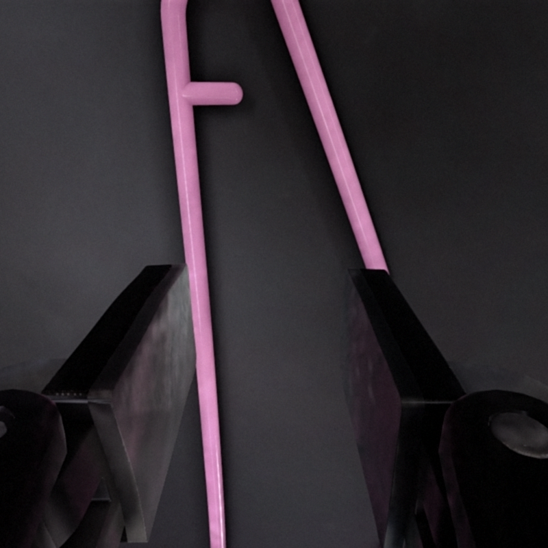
> Determine, in the wrist camera frame, whether the TCP must shift up or down to point straight at point [238, 84].
a) down
b) up
b
> which one closer to gripper, the pink hanger near [224, 93] or point [159, 16]?
a) the pink hanger near [224, 93]
b) point [159, 16]
a
> How far do the fingertips need to slide left or right to match up with point [238, 84]? [mm]
left 9 millimetres
> What's the forward offset of point [238, 84] from the fingertips along the tool axis?
a) 74 millimetres
b) 40 millimetres
c) 137 millimetres
a
